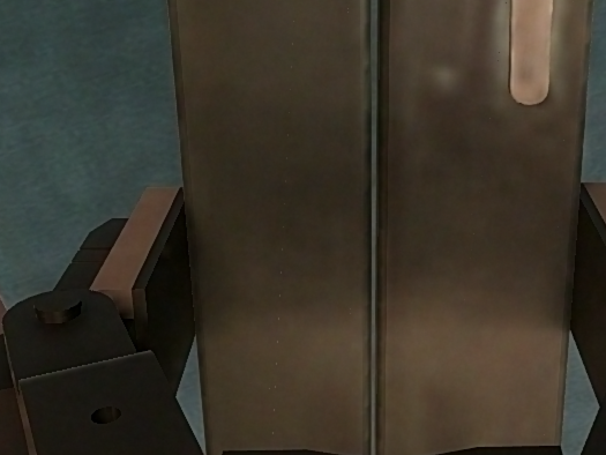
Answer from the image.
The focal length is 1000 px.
<question>Tell me the distance from the viewpoint to point x=107, y=91. [millimetres] Answer in JSON.</question>
<answer>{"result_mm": 277}</answer>
<question>What's the z-distance of point x=52, y=79 from the camera, in millimetres? Answer in JSON.</question>
<answer>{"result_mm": 276}</answer>
<question>Point x=84, y=245 nearer to the lens than point x=23, y=355? Answer in JSON.</question>
<answer>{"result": false}</answer>
<question>Point x=528, y=140 is how far from the camera, in millimetres? Answer in JSON.</question>
<answer>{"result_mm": 139}</answer>
